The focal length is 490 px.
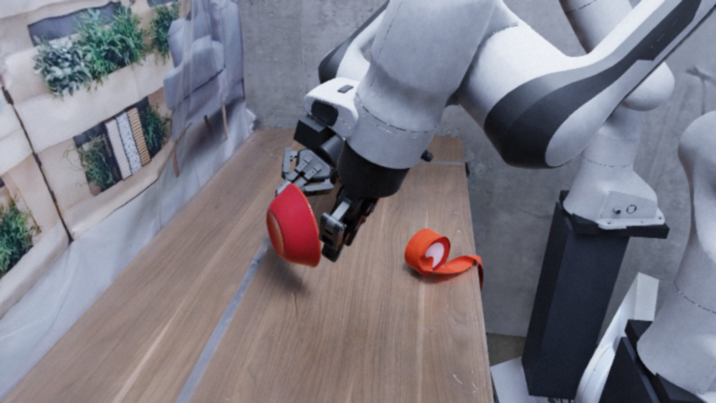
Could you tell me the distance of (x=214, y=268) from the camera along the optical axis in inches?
40.36

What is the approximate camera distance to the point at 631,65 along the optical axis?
0.40 m

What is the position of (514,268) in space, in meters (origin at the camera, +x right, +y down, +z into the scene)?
(0.610, 0.260, 1.900)

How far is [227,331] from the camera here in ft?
2.82

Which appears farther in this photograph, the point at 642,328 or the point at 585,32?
the point at 585,32

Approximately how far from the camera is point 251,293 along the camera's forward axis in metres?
0.95

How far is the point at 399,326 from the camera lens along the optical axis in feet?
2.86

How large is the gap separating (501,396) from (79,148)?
4.179 ft

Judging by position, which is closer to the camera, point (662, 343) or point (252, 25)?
point (662, 343)

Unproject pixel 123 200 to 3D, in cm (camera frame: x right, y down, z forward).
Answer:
(-48.1, -0.3, 99.7)

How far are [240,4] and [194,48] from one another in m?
0.40

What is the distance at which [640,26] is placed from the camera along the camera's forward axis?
0.39m

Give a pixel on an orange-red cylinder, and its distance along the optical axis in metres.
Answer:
(421,248), 0.960 metres

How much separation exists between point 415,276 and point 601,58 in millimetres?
667

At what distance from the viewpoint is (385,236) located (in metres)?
1.14

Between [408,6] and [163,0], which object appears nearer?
[408,6]

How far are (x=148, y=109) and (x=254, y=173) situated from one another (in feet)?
1.46

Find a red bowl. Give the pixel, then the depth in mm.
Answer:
(285, 232), 852 mm

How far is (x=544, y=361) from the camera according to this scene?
1372 mm
